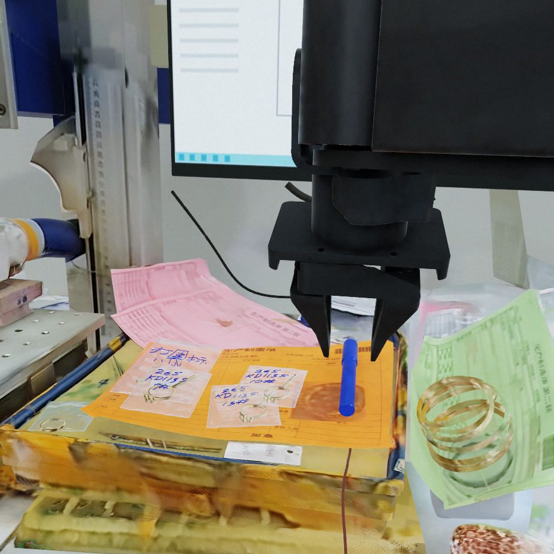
From where the picture was taken, the spot at pixel <471, 125> is about 15.3 cm away.
Along the camera's viewing axis, the clear ring bag at <191, 396> is 39.1 cm out.
Seen from the camera, the yellow rectangular block at <319, 550> lies at a depth of 31.9 cm.
The spot at pixel <294, 151> lies at roughly 27.0 cm from the camera.
